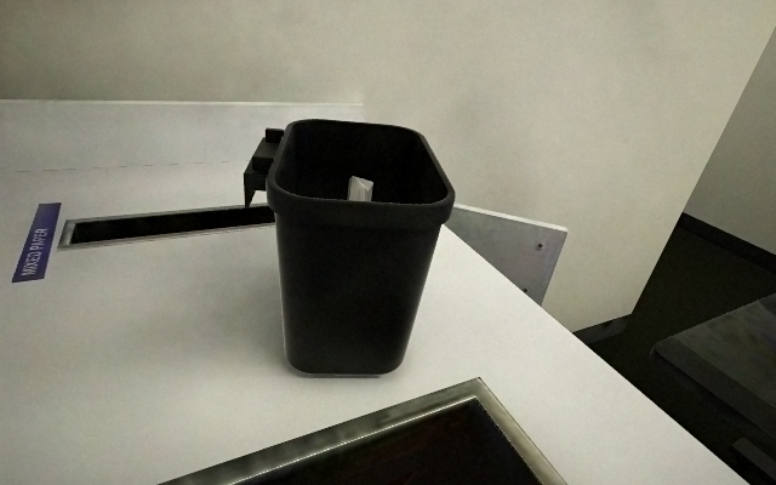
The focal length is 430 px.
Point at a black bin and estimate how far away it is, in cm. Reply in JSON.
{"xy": [352, 285], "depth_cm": 30.6}
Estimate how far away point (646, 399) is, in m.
0.380
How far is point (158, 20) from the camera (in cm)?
61.7
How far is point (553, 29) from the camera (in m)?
0.928
